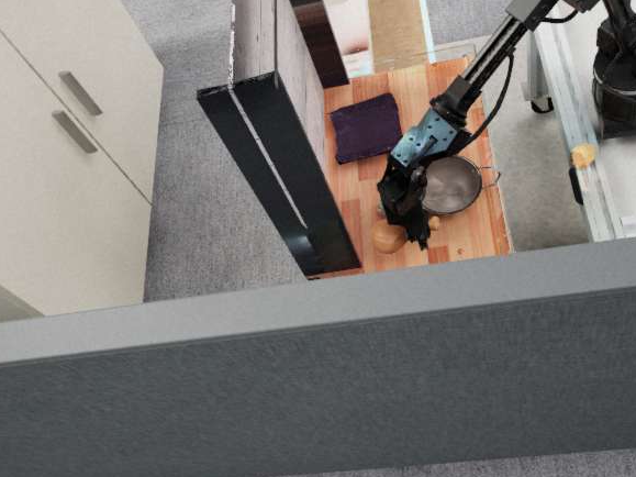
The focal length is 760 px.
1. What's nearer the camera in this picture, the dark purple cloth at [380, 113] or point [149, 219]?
dark purple cloth at [380, 113]
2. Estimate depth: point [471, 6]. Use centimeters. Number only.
200
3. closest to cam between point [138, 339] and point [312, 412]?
point [138, 339]
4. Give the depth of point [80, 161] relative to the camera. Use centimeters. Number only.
157
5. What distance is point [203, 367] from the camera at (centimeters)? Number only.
95
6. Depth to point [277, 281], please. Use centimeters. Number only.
176
